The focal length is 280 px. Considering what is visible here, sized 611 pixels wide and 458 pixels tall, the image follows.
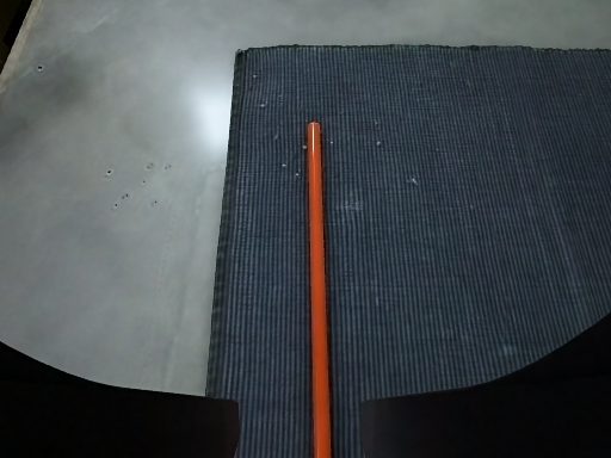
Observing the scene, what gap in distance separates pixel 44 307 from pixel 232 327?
4.53 inches

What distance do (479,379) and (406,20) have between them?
0.274 meters

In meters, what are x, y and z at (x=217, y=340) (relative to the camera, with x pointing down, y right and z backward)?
(0.064, -0.050, -0.163)

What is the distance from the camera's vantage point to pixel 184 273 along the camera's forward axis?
178mm

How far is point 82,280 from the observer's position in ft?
0.579

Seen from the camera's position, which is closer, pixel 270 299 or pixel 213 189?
pixel 270 299

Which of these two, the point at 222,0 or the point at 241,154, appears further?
the point at 222,0

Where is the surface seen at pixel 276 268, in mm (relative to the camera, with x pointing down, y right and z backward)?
(25, -18, -177)

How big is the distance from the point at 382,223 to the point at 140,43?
0.241m

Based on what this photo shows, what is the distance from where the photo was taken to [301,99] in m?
0.214

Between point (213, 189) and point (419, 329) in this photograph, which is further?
point (213, 189)

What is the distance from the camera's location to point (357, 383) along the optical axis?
158 millimetres

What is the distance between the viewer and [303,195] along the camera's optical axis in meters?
0.191

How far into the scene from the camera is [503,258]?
7.08 inches

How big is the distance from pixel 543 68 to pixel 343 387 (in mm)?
280

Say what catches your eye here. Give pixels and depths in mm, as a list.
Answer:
- orange straw (318,361): 154 mm

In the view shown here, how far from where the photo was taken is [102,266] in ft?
0.587

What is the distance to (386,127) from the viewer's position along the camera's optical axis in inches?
8.17
